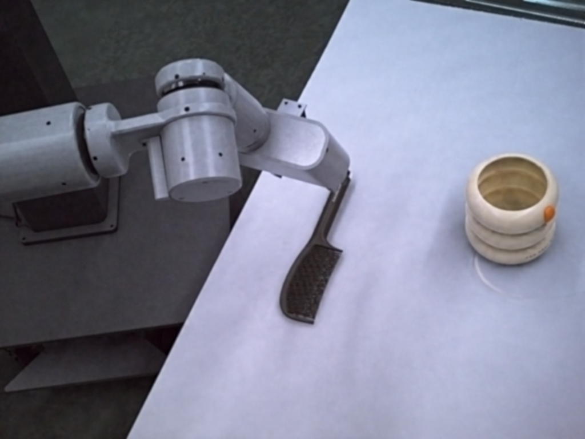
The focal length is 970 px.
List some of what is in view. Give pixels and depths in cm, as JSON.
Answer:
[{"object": "dark brown comb", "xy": [298, 282], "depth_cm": 116.4}, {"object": "cream ribbed cup", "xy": [505, 190], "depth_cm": 118.4}]

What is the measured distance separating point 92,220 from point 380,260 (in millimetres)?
690

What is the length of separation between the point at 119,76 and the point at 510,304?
1467mm

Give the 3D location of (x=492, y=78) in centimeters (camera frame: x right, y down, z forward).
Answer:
(27.1, -19.1, 131.7)

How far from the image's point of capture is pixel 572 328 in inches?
42.68

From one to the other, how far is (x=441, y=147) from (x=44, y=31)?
65.3 cm

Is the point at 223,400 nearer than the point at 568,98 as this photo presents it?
Yes

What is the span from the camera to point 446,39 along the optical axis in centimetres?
137.0

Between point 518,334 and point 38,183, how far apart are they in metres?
0.572

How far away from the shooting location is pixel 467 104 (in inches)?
51.07

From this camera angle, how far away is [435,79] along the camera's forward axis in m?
1.331

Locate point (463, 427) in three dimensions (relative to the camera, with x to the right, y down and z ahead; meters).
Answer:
(0.182, 0.222, 1.036)

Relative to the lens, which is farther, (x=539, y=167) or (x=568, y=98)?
(x=568, y=98)

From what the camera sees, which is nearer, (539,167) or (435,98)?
(539,167)

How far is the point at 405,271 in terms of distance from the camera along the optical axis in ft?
3.806

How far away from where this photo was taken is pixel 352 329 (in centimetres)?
112.5

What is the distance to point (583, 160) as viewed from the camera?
121.6 centimetres

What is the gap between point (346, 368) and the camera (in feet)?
3.598
